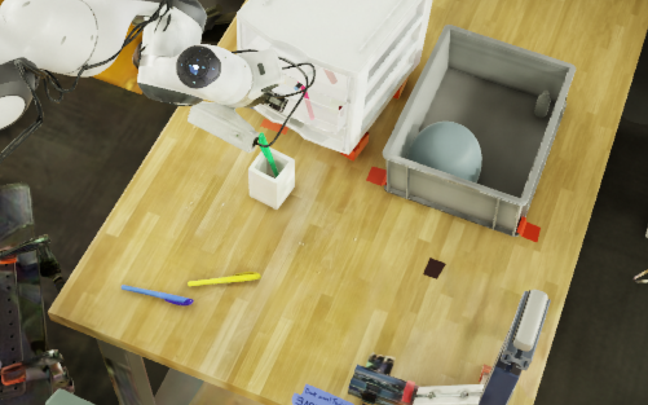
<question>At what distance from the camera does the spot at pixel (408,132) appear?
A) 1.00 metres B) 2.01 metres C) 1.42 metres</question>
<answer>B) 2.01 metres</answer>
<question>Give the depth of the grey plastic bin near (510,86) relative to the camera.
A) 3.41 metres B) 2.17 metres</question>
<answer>B) 2.17 metres</answer>
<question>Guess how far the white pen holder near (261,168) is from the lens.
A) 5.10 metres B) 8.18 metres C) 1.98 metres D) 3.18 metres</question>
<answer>C) 1.98 metres</answer>
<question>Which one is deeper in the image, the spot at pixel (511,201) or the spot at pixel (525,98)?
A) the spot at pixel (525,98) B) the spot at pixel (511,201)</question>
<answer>A) the spot at pixel (525,98)</answer>
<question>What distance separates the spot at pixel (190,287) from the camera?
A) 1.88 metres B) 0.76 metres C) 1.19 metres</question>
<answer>A) 1.88 metres</answer>
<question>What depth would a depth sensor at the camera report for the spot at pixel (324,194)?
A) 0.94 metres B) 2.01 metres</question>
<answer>B) 2.01 metres</answer>
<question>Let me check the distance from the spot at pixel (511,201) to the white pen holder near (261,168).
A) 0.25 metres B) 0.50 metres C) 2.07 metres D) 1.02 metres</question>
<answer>B) 0.50 metres</answer>
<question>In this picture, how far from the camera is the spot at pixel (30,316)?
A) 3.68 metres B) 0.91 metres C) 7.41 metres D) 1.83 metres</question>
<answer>D) 1.83 metres</answer>
